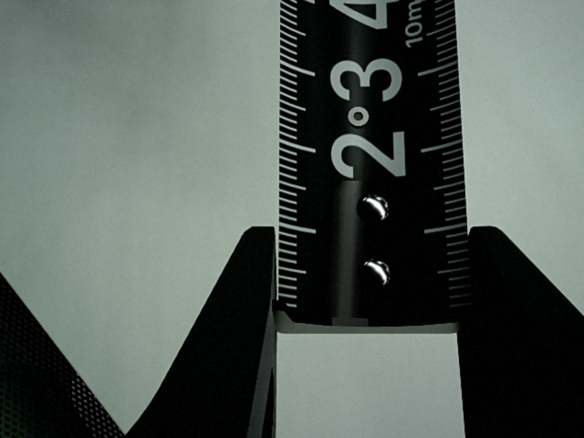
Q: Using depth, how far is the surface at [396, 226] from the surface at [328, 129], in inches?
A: 0.6 in
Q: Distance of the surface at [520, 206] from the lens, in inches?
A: 14.3 in
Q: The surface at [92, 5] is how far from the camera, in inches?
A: 15.4 in
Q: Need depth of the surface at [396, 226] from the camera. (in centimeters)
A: 9.4 cm
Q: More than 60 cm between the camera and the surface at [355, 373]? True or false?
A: False
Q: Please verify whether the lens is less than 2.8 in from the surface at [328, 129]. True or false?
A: False
